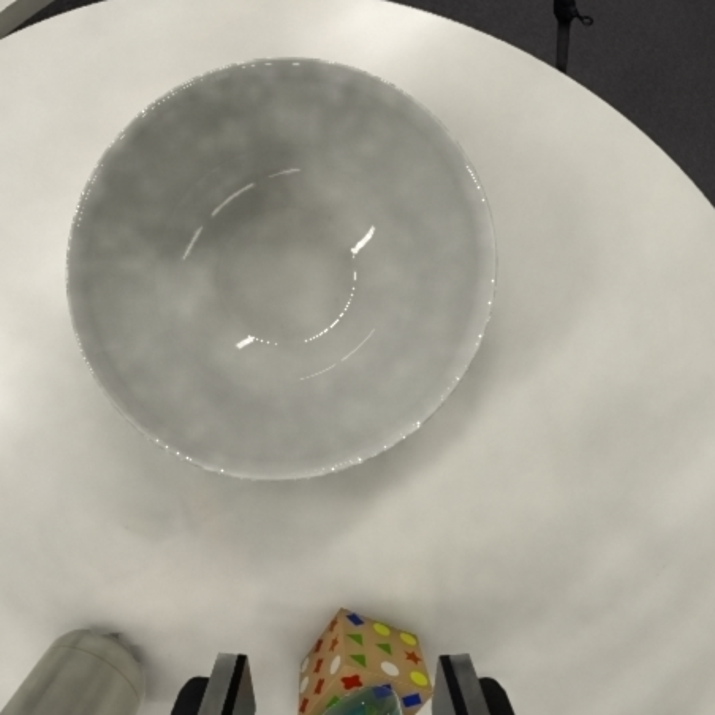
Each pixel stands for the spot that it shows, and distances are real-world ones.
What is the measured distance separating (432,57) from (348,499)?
0.249m

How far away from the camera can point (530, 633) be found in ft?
0.870

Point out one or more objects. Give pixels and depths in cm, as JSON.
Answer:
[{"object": "patterned cube", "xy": [391, 649], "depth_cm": 22.9}, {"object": "bowl", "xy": [302, 296], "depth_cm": 22.8}]

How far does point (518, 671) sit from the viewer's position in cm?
26.8

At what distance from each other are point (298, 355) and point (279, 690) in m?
0.219

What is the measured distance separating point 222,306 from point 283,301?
30 millimetres

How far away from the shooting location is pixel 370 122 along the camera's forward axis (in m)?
0.172

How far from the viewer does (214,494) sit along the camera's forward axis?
23.9cm

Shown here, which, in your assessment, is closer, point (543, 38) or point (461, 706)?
point (461, 706)

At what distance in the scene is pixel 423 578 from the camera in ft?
0.832

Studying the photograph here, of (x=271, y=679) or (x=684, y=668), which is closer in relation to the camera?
(x=271, y=679)

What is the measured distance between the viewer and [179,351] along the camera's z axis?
20.4cm

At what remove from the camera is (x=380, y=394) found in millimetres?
195

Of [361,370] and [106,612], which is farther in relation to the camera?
[106,612]

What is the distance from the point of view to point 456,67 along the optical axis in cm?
23.1

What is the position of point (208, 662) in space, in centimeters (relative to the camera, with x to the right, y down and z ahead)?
(-9.2, 19.2, 24.7)

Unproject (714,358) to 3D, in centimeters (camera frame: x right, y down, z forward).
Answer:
(24.3, 0.2, 26.2)

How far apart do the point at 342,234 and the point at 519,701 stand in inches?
13.32
